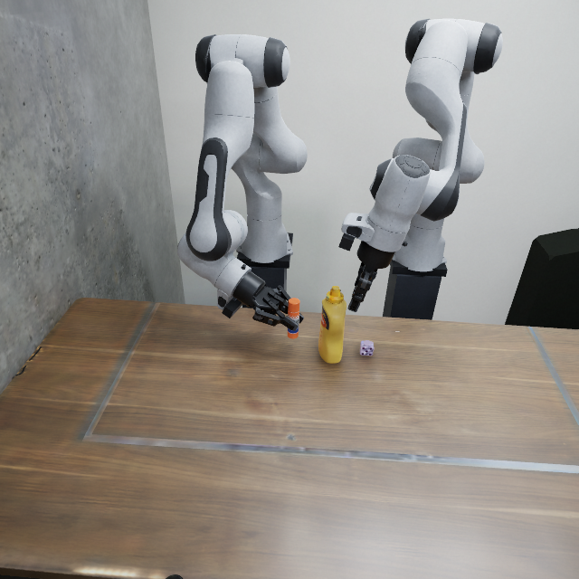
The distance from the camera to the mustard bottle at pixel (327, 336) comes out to 44.5in.
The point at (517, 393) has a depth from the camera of 43.2in.
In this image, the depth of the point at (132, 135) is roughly 66.6in.
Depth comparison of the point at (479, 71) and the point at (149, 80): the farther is the point at (149, 80).
